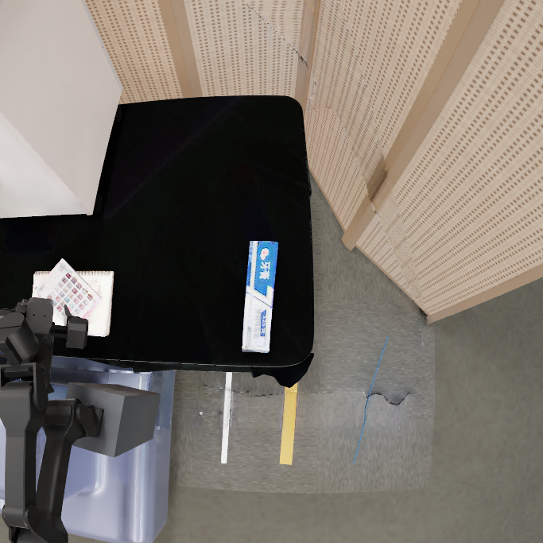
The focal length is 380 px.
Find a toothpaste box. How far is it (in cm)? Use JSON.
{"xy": [252, 316], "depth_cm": 76.8}
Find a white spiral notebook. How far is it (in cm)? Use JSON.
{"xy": [96, 324], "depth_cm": 82.5}
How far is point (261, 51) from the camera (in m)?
1.056
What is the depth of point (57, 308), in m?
0.823
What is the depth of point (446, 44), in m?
0.530
